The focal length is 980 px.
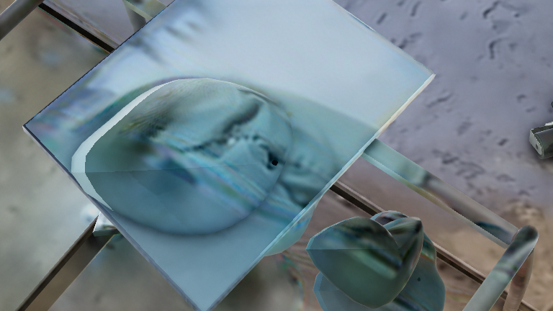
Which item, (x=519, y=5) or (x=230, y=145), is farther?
(x=519, y=5)

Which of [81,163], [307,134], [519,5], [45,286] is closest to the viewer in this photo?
[81,163]

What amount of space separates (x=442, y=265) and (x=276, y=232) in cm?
43.8

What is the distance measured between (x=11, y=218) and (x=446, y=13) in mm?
648

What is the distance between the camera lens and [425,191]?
0.856 metres

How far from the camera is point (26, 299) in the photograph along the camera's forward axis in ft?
3.946

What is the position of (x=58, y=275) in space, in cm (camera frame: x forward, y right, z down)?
(123.2, -27.4, 15.1)

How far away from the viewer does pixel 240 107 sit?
0.835 m

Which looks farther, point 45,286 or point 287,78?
point 45,286

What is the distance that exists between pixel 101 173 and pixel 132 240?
65 millimetres

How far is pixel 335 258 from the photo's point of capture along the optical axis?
823mm

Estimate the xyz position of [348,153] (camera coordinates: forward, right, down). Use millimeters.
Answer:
(862, 63, -2)

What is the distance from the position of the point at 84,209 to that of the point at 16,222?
3.46 inches

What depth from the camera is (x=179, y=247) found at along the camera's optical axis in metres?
0.818

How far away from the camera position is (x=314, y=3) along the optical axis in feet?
3.036

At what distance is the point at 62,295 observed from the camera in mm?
1206

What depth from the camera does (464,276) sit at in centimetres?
120.4
